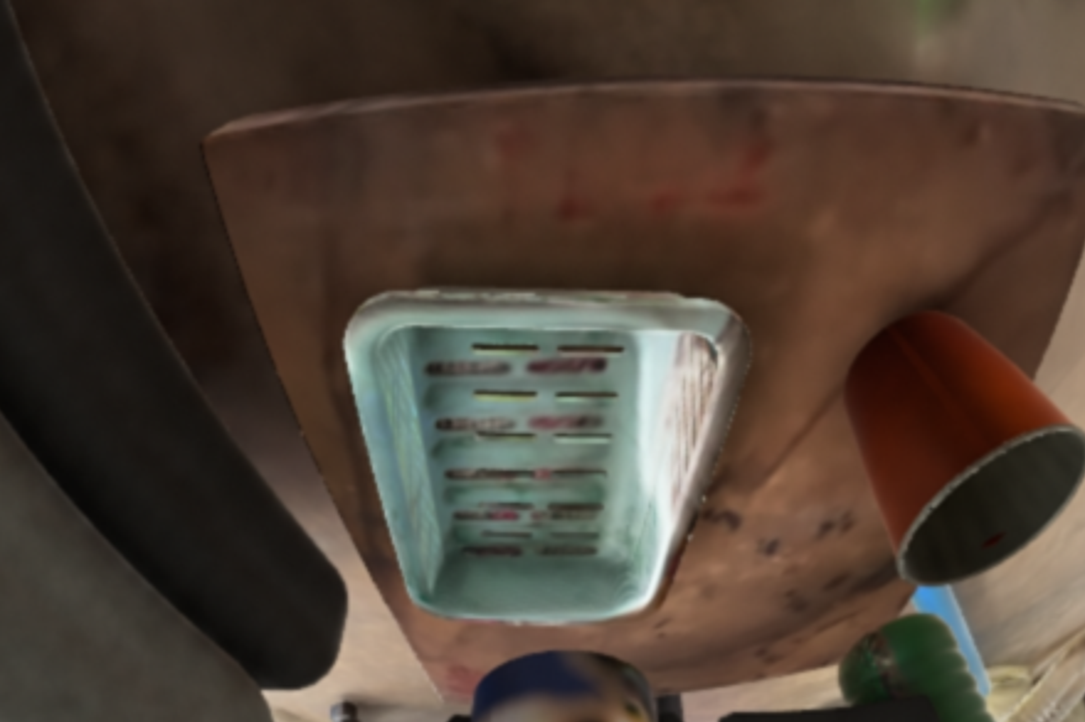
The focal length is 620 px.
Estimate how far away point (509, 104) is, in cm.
13.8
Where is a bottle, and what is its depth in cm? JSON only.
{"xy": [1039, 718], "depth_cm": 51.5}
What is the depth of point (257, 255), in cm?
15.7
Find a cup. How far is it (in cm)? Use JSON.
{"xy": [967, 422], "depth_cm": 12.4}
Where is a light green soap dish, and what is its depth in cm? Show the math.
Position in the image: (417, 333)
Endpoints: (370, 452), (717, 462)
Apparent span = sqrt((717 - 370)^2 + (462 - 452)^2) = 347 px
True span ≈ 9.5 cm
Depth = focal length * true span / apparent span = 620 * 9.5 / 347 = 17.0 cm
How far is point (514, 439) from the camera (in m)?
0.190
